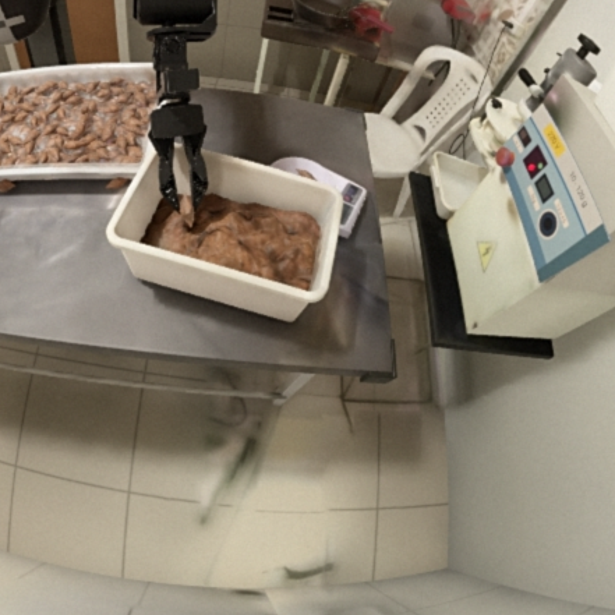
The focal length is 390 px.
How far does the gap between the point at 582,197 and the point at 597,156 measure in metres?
0.083

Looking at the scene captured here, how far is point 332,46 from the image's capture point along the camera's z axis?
1414 mm

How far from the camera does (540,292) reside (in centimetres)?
73.0

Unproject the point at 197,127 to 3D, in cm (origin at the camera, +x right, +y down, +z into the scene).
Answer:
(-16.2, -27.0, 52.7)

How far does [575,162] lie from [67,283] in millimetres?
984

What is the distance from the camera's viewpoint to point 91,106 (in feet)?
2.455

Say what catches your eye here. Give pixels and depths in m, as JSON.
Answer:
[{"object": "cream food machine", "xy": [545, 239], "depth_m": 0.675}, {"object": "large white tray", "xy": [105, 155], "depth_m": 0.701}, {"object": "deep white tub", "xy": [271, 300], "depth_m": 0.616}, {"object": "dark metal stand", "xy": [350, 41], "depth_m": 1.395}, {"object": "plastic chair", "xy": [389, 152], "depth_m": 1.655}]

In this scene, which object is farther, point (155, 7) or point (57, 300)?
point (57, 300)

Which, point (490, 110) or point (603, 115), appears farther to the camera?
point (490, 110)

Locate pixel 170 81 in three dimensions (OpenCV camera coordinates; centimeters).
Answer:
(-16.2, -27.6, 40.0)

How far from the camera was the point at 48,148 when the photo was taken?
0.694 m

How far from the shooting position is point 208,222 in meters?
0.639

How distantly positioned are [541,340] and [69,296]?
1.261m

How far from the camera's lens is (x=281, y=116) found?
0.926m

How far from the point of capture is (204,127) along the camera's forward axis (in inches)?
20.93

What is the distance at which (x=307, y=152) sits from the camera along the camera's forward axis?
0.891 metres

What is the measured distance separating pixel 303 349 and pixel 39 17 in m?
1.099

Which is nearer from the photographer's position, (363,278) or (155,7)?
(155,7)
